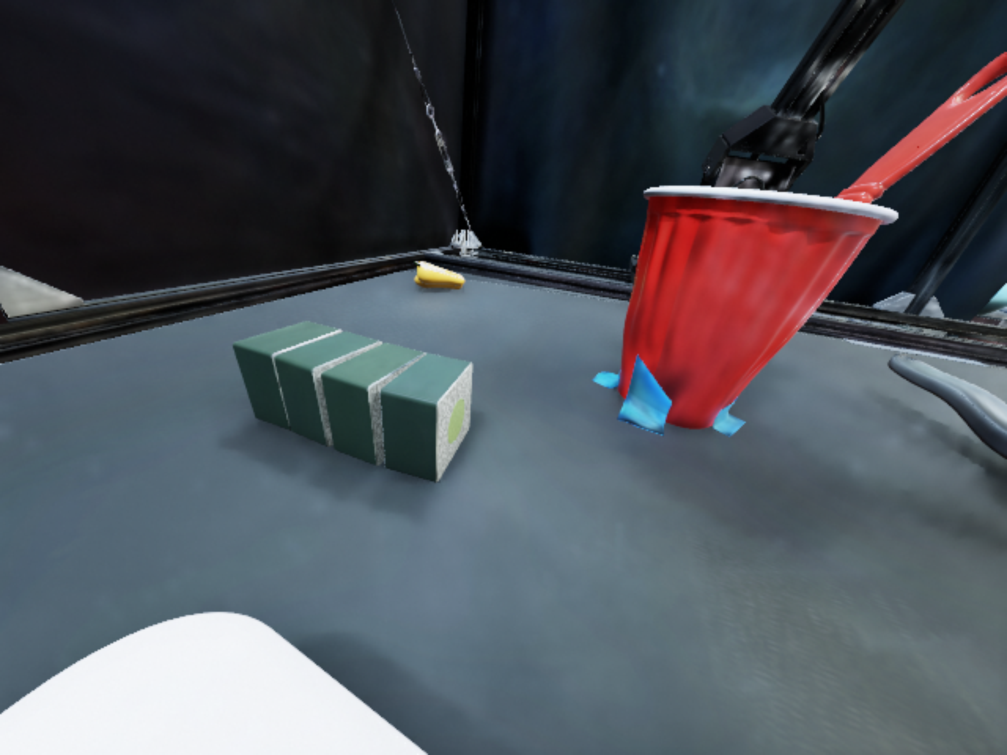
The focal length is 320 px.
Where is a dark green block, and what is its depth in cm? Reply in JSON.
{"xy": [428, 445], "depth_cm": 11.7}
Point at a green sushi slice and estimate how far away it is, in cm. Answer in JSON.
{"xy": [298, 392], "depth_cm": 12.7}
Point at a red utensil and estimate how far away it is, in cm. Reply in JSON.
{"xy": [881, 178], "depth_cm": 14.0}
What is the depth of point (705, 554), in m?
0.110
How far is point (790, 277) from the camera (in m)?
0.131
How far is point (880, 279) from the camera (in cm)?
52.5
